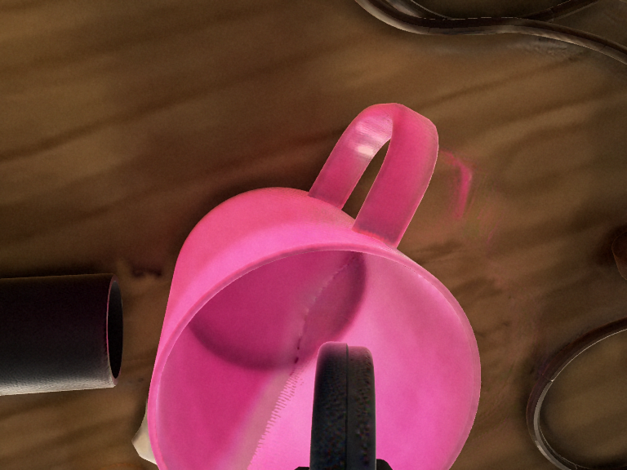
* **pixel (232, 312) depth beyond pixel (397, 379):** 38 mm
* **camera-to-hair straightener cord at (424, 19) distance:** 199 mm
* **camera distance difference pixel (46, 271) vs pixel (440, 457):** 55 mm
